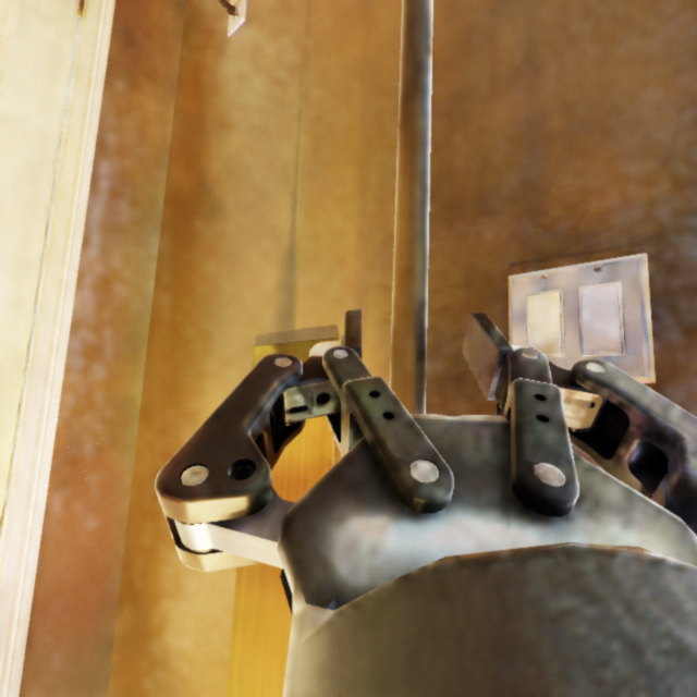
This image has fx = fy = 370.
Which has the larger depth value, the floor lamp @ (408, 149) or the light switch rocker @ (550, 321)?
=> the light switch rocker
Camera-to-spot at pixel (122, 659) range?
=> about 85.8 cm
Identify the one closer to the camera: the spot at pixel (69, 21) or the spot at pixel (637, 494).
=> the spot at pixel (637, 494)
